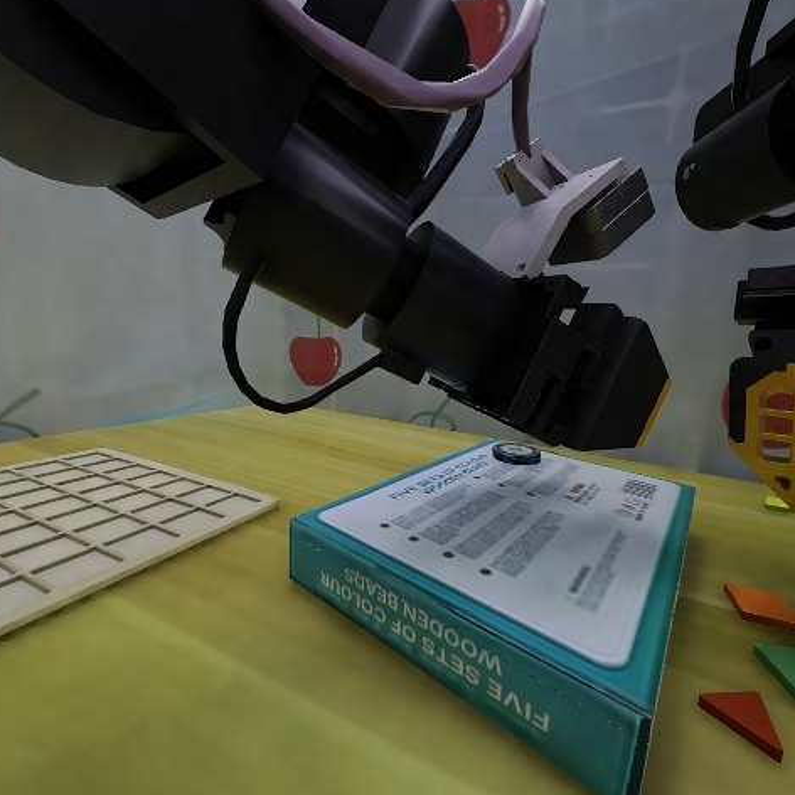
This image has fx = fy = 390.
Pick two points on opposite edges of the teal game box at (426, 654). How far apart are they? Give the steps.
True size: about 16.1 cm
Endpoints: (290, 575), (643, 780)
Size in pixels = sqrt((643 - 290)^2 + (780 - 575)^2) = 408 px
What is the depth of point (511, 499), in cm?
24.0
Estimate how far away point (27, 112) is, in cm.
8.2
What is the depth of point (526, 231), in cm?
17.8
